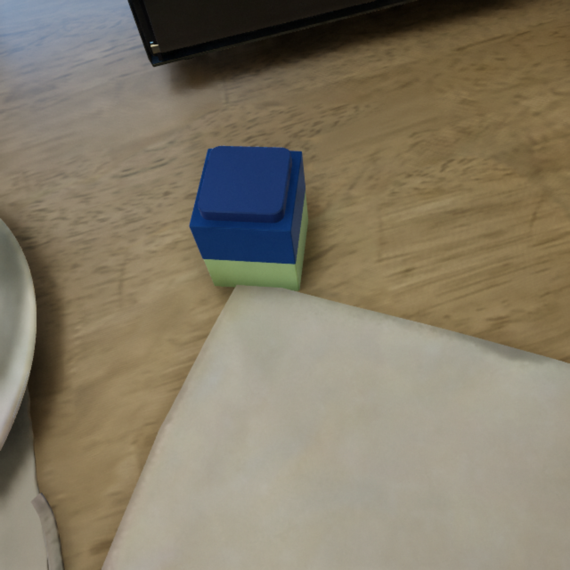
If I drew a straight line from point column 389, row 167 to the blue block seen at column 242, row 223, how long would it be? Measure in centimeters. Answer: 8.2
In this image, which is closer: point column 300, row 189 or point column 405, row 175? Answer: point column 300, row 189
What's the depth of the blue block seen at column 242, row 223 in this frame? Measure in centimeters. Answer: 17.6
